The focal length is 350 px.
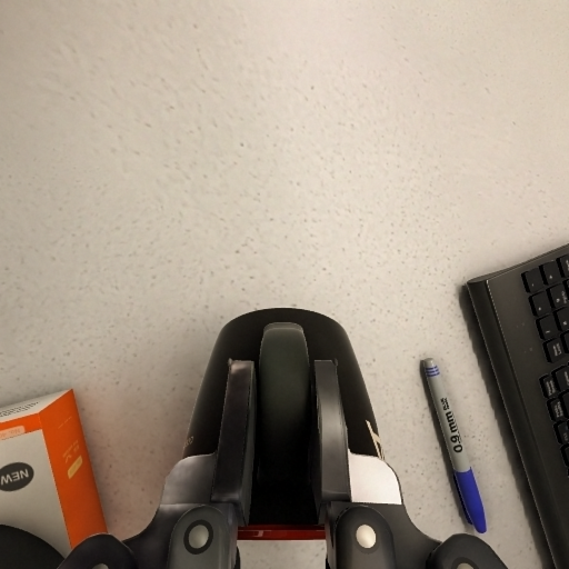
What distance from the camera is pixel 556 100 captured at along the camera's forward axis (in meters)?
0.29

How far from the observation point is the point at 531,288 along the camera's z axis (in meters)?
0.26

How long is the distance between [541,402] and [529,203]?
156mm

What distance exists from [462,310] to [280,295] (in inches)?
5.71

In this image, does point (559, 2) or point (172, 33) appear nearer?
point (172, 33)

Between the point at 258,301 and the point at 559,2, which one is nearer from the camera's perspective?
the point at 258,301

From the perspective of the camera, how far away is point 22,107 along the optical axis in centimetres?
22.4

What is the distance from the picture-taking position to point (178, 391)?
237mm

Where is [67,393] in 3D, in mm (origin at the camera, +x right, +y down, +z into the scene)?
(-135, 68, 218)

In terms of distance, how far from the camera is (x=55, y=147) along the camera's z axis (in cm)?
22.6

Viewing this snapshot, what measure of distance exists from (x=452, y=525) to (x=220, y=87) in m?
0.37

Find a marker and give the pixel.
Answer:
[460, 453]

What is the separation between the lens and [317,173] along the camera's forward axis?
0.840 ft

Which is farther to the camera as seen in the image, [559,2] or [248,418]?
[559,2]

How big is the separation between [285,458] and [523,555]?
12.29 inches

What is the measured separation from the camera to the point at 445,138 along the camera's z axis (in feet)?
0.90

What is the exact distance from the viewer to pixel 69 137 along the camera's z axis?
0.23 metres

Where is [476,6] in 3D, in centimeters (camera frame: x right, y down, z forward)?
(15.3, -22.3, 28.0)
